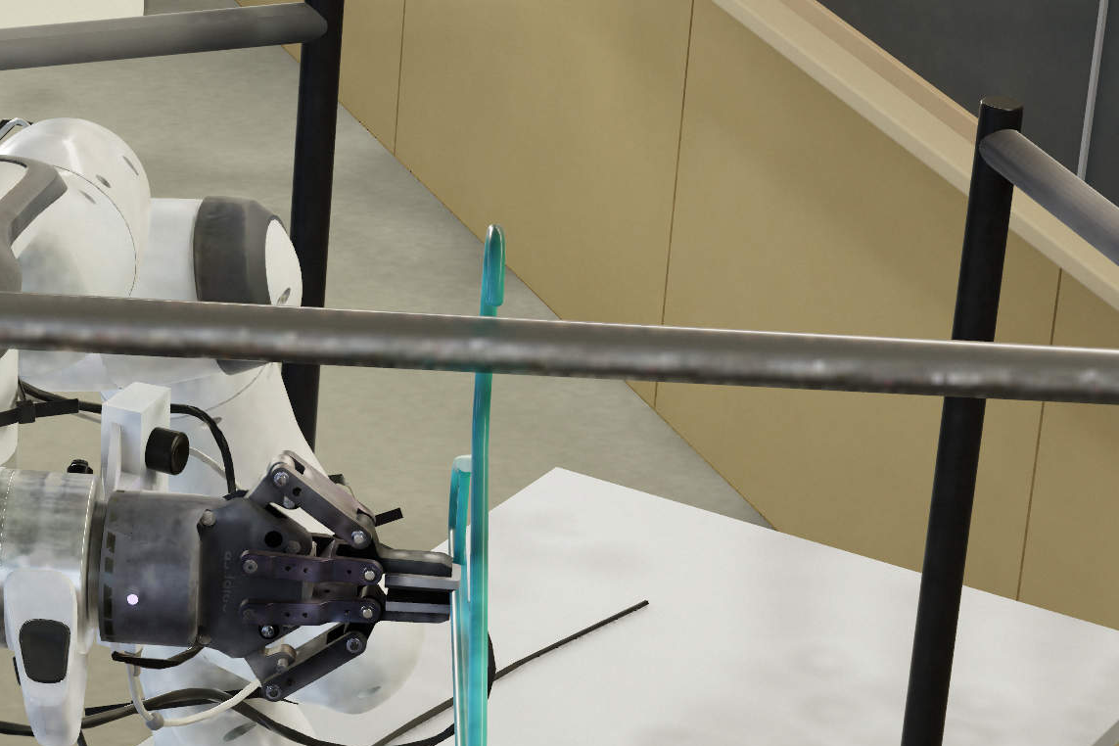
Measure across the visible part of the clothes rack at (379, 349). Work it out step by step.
Real size ~ 2.5 cm
Opposite edges: (490, 372), (493, 316)
Size in pixels = sqrt((493 - 490)**2 + (372 - 316)**2) = 56 px
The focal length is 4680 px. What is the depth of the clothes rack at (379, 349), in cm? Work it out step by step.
Depth = focal length * real size / size in pixels = 4680 * 2.5 / 56 = 208.9 cm
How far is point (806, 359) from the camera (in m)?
2.083
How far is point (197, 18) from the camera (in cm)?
340.0
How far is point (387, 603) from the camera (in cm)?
227.0
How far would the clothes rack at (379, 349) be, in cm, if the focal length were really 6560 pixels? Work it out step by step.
Depth = focal length * real size / size in pixels = 6560 * 2.5 / 56 = 292.9 cm
